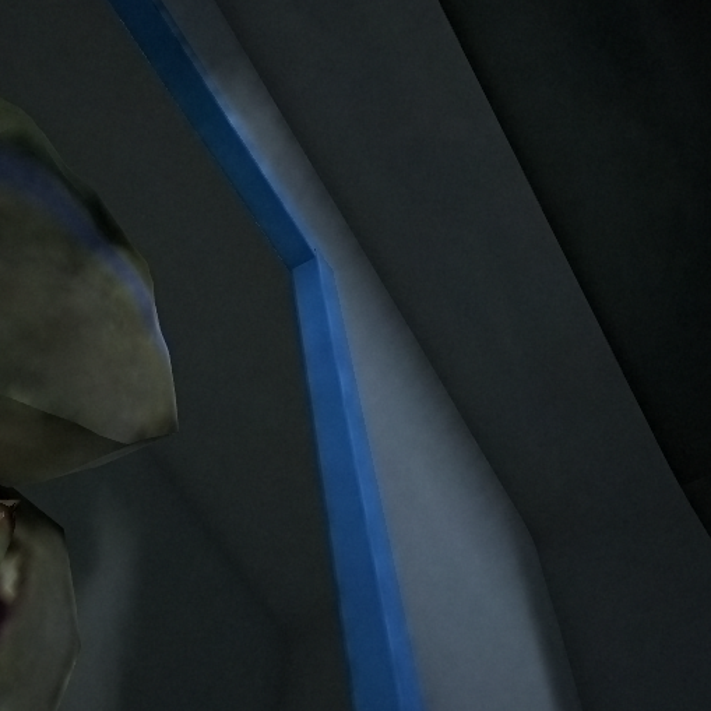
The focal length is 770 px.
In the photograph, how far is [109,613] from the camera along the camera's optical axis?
0.315 metres

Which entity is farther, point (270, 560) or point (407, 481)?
point (270, 560)

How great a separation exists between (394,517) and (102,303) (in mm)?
102

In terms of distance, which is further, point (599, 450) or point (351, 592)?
point (599, 450)

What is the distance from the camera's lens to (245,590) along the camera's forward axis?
422mm

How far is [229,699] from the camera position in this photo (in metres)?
0.365

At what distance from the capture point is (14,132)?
9.26 inches

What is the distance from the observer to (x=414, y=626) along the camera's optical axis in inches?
7.29

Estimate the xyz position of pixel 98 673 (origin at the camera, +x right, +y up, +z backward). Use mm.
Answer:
(-98, -121, -295)

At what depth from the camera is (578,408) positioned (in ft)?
1.267

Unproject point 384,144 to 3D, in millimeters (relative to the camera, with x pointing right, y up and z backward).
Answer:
(13, 91, -331)

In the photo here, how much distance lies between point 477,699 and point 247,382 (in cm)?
20.8

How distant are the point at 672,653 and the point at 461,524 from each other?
0.121m

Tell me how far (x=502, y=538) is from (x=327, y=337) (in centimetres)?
16.8

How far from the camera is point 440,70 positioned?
31.9cm

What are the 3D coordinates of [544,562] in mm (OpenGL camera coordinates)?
(95, -104, -398)

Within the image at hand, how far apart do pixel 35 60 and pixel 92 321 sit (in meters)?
0.165

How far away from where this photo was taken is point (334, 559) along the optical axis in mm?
164

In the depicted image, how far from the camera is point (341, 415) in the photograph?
18.8 cm

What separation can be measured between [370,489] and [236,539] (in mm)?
258

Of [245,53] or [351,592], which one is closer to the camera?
[351,592]

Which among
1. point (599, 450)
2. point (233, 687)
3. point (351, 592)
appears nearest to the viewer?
point (351, 592)

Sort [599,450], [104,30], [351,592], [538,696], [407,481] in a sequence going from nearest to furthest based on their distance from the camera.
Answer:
[351,592]
[407,481]
[538,696]
[104,30]
[599,450]
